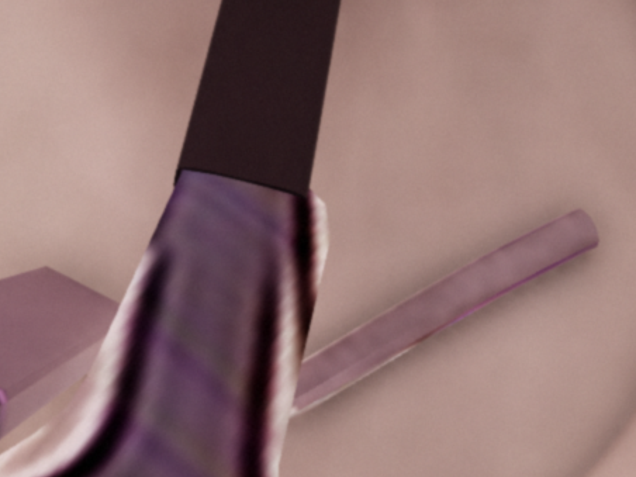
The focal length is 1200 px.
the spot at pixel (538, 215) → the long thin rod at (473, 291) length: 0.03 metres.
the long thin rod at (473, 291) vs the spot at pixel (127, 467) closest: The spot at pixel (127, 467).
camera-to-spot at pixel (283, 13) distance: 0.21 metres.
the spot at pixel (538, 215) depth estimate: 0.30 metres.
